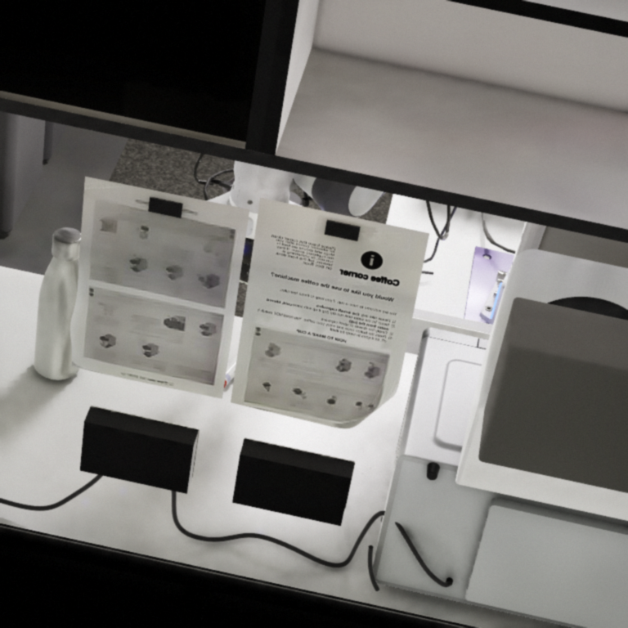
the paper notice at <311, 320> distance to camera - 2.2 m
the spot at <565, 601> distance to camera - 2.4 m
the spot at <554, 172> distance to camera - 2.1 m
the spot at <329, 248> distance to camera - 2.1 m
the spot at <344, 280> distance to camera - 2.1 m
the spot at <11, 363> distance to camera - 2.7 m
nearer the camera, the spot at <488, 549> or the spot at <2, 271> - The spot at <488, 549>
